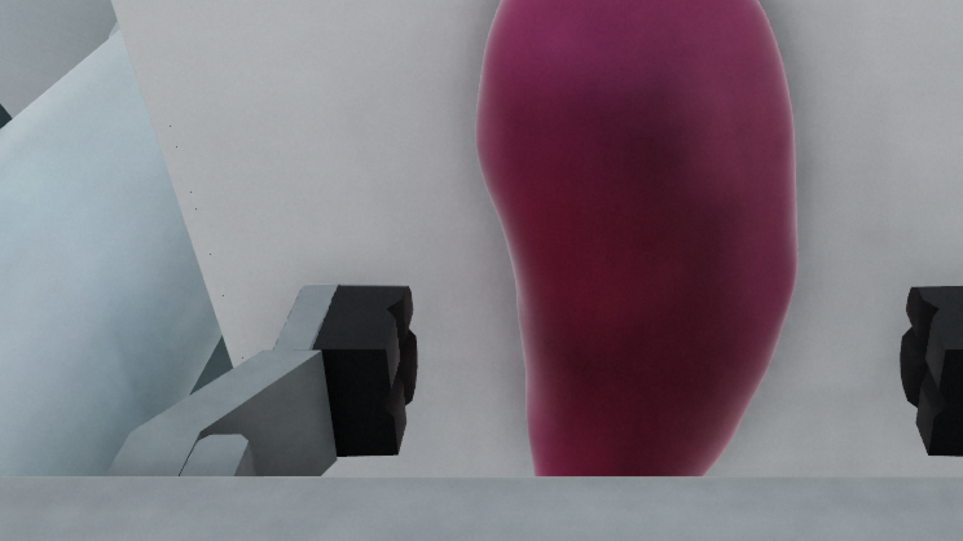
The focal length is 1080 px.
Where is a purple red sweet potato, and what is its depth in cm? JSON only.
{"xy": [637, 368], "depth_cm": 15.3}
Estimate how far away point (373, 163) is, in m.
0.183
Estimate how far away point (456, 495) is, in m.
0.102
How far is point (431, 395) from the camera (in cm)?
20.5
